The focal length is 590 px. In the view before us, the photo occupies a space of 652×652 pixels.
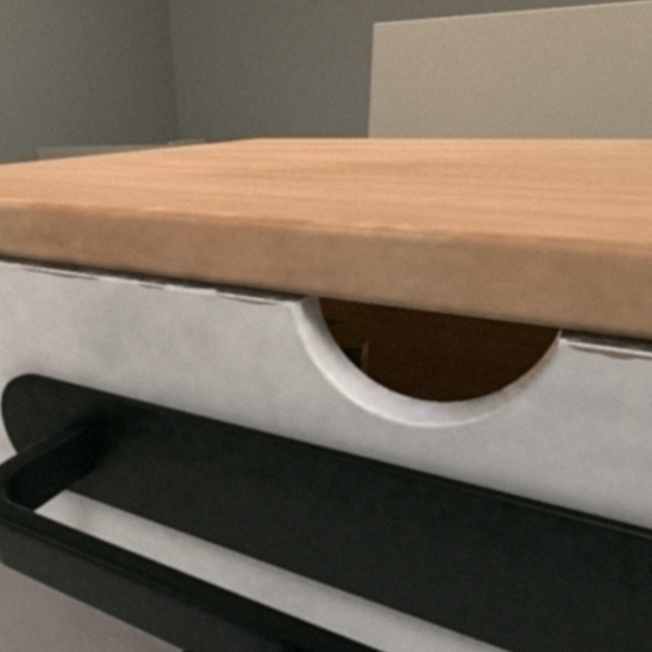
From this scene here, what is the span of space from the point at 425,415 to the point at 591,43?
1499 millimetres

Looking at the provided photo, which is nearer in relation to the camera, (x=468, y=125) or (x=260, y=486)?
(x=260, y=486)

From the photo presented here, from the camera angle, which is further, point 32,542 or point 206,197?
point 206,197

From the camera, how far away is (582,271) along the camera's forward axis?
0.08m

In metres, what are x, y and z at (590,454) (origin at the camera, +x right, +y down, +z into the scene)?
(0.038, 0.019, 0.087)

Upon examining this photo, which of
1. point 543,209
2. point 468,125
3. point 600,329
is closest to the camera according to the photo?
point 600,329

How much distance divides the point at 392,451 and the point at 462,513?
0.01m

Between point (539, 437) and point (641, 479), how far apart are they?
0.046 ft

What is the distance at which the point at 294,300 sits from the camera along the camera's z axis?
102 mm

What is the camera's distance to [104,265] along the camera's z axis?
0.378 feet

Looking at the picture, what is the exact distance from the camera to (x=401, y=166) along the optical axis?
0.19 m

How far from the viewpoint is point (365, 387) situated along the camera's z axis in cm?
10.6

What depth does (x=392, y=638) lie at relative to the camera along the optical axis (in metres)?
0.11

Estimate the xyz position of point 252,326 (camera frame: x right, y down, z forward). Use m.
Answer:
(-0.013, 0.000, 0.105)

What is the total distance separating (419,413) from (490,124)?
4.934 feet

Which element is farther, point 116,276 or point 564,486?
point 116,276

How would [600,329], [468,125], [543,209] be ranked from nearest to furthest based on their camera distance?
[600,329] < [543,209] < [468,125]

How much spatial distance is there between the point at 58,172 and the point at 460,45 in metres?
1.45

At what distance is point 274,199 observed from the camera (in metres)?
0.12

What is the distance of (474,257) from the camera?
0.283ft

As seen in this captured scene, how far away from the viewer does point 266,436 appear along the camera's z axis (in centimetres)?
10.8

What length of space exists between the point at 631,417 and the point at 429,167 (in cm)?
11.5

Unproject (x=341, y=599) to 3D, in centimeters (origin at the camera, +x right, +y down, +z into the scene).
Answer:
(0.3, 5.6, 11.6)
